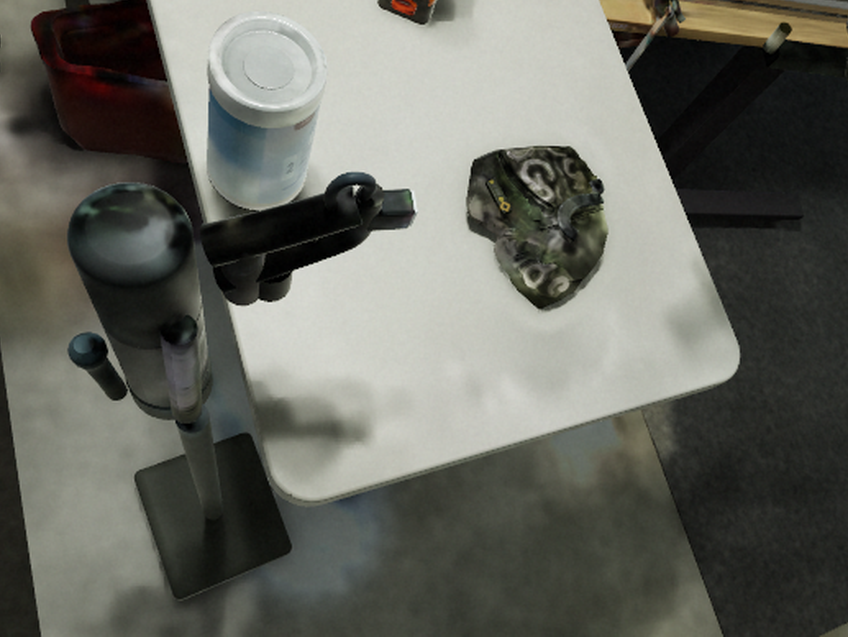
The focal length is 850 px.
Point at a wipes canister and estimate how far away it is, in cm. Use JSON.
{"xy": [261, 168], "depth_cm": 85.8}
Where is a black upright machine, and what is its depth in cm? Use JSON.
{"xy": [145, 276], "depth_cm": 58.3}
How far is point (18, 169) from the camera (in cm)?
172.5
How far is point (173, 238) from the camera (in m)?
0.594
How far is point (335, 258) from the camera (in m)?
0.959
